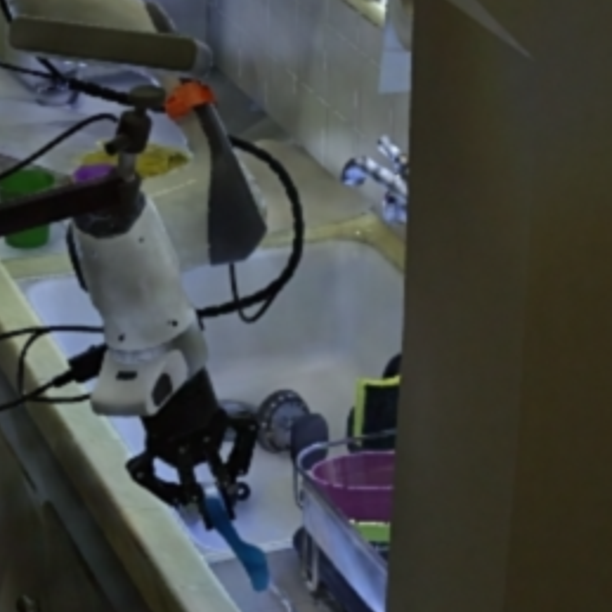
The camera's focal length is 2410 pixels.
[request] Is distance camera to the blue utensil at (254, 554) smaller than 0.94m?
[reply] no
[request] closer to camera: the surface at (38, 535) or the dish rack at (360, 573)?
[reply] the dish rack at (360, 573)
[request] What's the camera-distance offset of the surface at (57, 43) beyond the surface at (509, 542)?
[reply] 1.10m
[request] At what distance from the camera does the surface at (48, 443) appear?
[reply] 2.66m
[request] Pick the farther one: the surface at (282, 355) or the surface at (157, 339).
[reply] the surface at (282, 355)
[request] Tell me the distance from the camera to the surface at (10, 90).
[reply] 3.58m
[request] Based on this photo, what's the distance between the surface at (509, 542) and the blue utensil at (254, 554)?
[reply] 1.35m
